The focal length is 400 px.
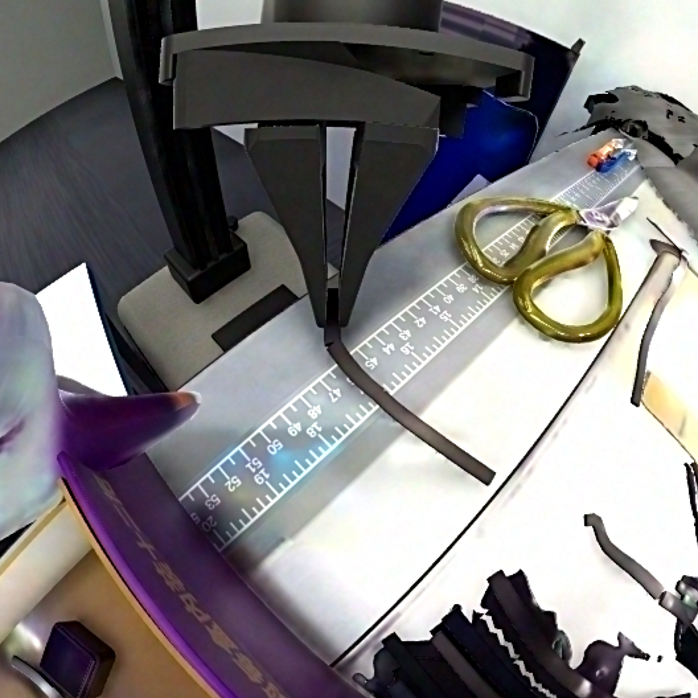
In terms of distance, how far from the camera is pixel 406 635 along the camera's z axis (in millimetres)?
104

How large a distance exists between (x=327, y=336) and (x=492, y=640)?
4.91 inches

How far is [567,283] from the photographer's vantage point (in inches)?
7.48

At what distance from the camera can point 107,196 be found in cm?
137.8

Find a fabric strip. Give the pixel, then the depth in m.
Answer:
(455, 451), 0.136 m

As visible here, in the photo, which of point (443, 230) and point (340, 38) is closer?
point (340, 38)

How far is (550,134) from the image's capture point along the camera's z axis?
641 millimetres

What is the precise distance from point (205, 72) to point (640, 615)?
0.24 meters

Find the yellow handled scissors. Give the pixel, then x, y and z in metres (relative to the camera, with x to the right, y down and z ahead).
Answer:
[526, 276], at (0.084, -0.036, 0.174)

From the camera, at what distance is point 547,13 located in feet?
1.55

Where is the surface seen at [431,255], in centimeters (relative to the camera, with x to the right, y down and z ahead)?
(4.0, -4.7, 19.1)

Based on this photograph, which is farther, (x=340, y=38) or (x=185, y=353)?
(x=185, y=353)

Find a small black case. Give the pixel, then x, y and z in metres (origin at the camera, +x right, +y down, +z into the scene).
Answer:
(73,662), at (-0.095, 0.096, 0.078)

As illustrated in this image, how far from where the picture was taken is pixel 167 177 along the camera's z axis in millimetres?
588

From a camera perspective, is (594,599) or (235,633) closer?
(235,633)

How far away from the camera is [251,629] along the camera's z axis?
0.08 metres

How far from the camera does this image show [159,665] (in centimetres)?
9.2

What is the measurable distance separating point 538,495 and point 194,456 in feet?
0.43

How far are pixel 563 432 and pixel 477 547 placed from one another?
62mm

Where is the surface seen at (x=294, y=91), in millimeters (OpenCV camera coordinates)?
(-15, -66, 87)
